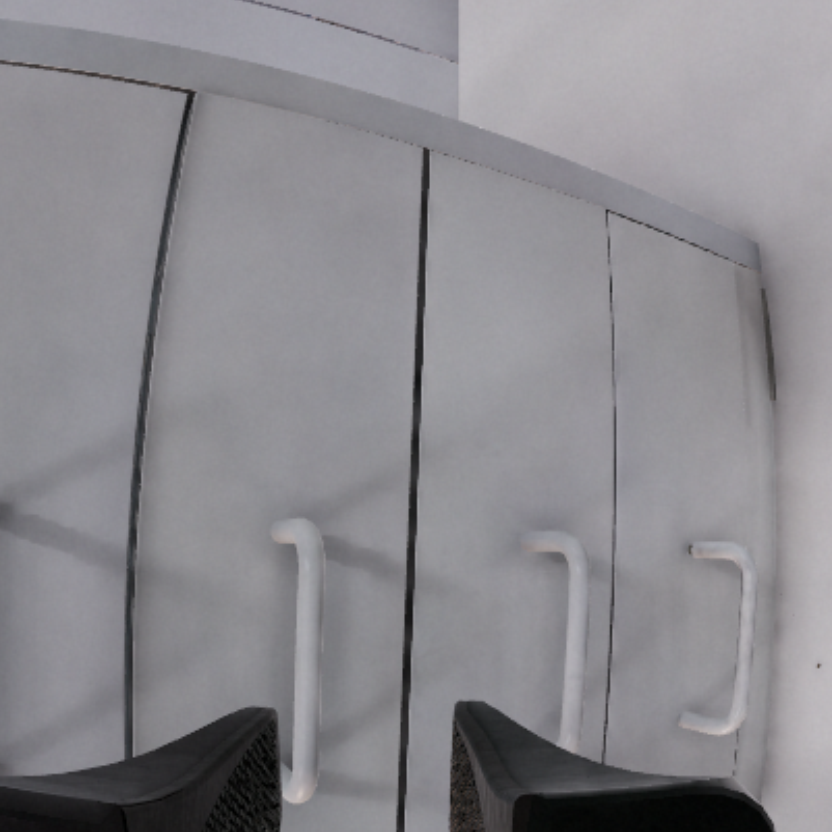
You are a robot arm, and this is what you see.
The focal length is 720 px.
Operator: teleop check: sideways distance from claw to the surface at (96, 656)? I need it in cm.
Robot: Left 6.9 cm
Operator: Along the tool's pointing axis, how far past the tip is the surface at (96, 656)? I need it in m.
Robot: 0.039 m
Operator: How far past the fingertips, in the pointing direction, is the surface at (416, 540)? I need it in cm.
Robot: 8.3 cm
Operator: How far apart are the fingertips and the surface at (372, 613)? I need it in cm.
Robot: 7.4 cm
